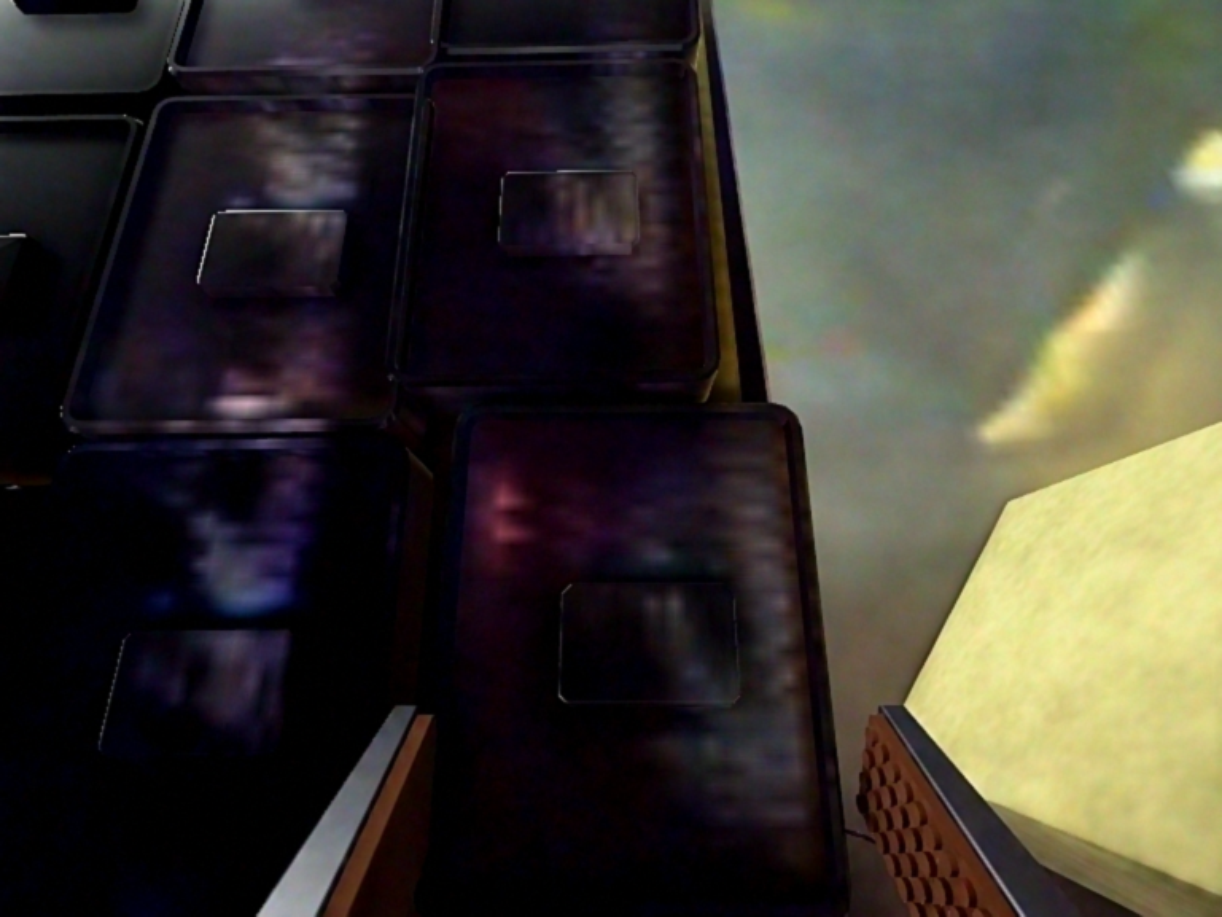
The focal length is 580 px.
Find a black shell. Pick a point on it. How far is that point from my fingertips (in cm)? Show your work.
Where the fingertips would meet: pixel (644, 711), depth: about 11.9 cm
Black shell: pixel (557, 159), depth: about 14.7 cm
Forward = object depth - fingertip depth = 14.7 - 11.9 = 2.8 cm
Right of the fingertips: about -2.0 cm
Down from the fingertips: about -12.7 cm
Distance = sqrt(forward^2 + right^2 + down^2) = sqrt(2.8^2 + (-2.0)^2 + (-12.7)^2) = 13.2 cm
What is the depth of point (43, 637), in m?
0.112
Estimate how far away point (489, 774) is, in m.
0.105
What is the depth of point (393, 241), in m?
0.141
